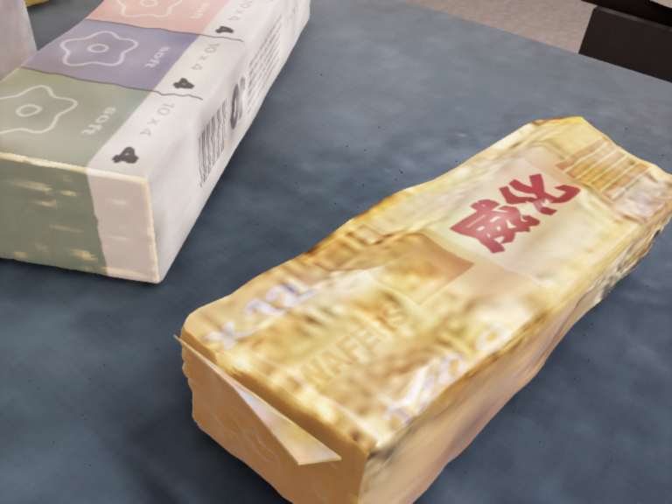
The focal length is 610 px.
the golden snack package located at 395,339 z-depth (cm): 14.9
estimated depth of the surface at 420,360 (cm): 14.2
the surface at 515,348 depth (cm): 15.4
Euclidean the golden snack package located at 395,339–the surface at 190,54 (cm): 16.6
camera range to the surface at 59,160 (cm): 19.2
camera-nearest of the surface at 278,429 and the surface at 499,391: surface at 278,429
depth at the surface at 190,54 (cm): 25.4
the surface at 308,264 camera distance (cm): 16.9
